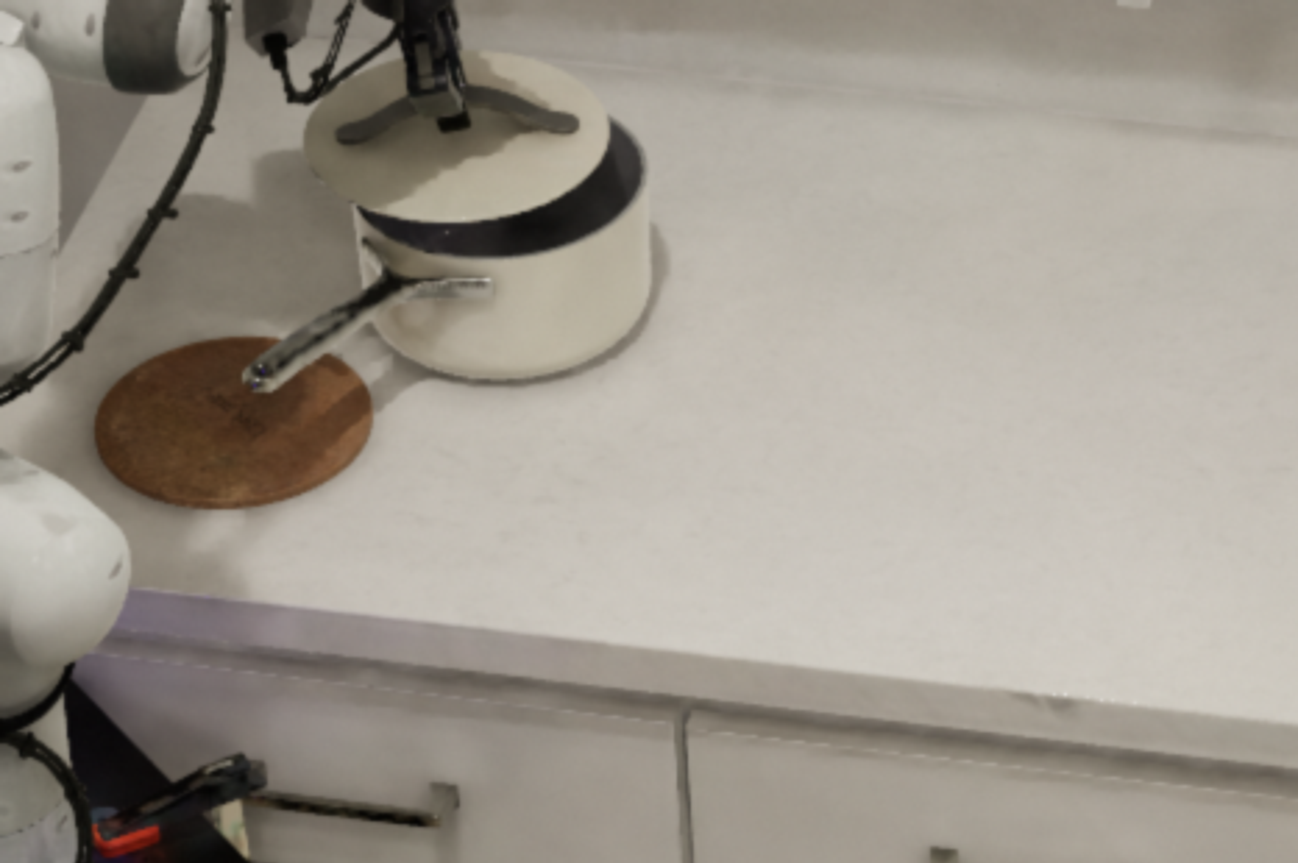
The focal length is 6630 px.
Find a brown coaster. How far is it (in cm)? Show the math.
Pixel: (165, 413)
Edges: (94, 423), (372, 423)
Apparent size = 372 - 94 = 278 px
Physical size ~ 18.4 cm
Distance from the camera = focal length * physical size / apparent size = 6630 * 18.4 / 278 = 438.8 cm
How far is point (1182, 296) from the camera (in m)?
4.473
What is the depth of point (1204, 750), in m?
4.140
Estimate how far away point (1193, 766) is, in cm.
419.3
